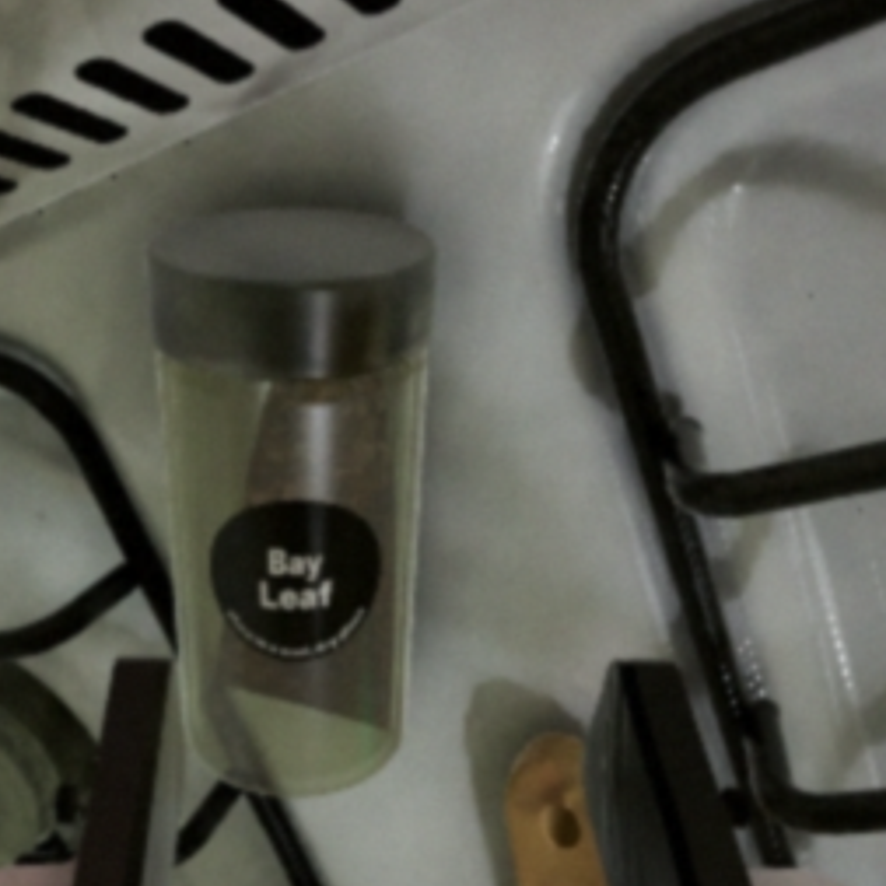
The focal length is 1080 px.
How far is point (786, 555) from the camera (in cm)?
20.1
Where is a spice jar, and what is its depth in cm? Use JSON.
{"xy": [288, 562], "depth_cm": 16.4}
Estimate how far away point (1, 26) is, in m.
0.122
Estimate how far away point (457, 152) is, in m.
0.166
